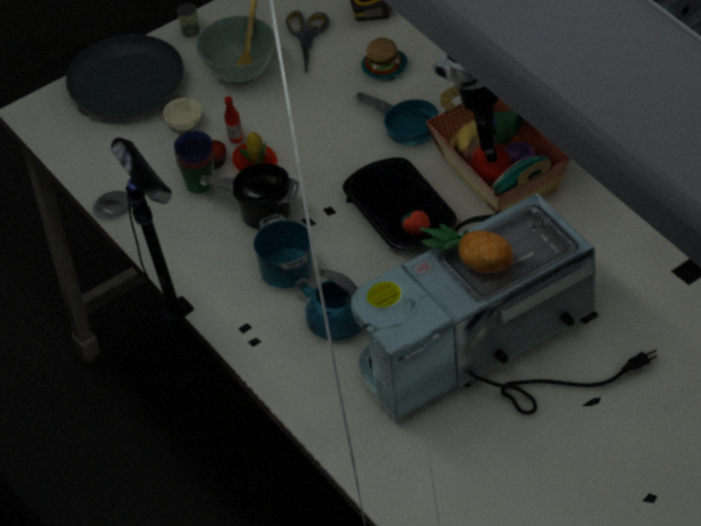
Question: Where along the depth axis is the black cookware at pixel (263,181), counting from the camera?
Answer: Around 14.5 feet

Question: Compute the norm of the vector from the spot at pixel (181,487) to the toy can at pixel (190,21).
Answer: Around 3.4 feet

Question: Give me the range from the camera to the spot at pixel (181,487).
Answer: Around 16.5 feet

